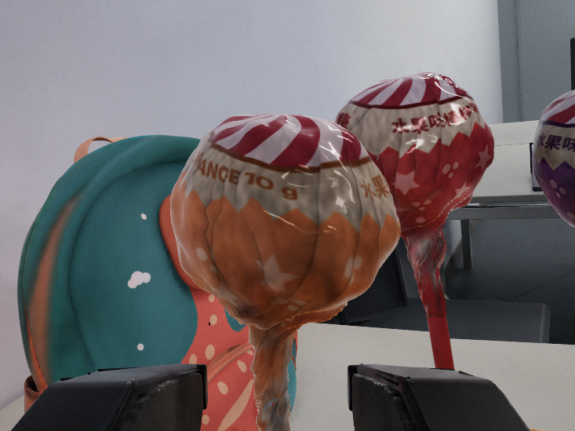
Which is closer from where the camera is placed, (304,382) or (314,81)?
(304,382)

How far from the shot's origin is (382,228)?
6.7 cm

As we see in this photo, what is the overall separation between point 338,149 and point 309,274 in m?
0.015

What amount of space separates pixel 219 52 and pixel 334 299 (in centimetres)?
102.4

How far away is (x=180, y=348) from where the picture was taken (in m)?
0.417

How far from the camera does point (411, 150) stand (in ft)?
0.313

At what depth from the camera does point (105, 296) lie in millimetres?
371

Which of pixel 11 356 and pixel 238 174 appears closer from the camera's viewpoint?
pixel 238 174

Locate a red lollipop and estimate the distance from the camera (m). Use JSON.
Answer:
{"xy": [434, 180], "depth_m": 0.097}

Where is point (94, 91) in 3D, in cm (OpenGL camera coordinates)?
(-25.4, 16.3, -76.0)

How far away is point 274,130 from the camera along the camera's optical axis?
66 mm

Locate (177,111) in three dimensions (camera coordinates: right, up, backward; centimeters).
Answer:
(-17.5, 16.5, -92.2)

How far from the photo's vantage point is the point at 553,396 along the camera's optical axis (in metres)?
0.510

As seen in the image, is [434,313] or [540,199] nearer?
[434,313]

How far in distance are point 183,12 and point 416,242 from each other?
0.919 metres

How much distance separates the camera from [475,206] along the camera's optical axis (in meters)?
1.495

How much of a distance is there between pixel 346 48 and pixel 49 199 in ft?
4.542

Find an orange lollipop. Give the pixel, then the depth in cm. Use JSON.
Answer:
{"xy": [281, 191], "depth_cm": 6.2}

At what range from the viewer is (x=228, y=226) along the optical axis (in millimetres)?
62
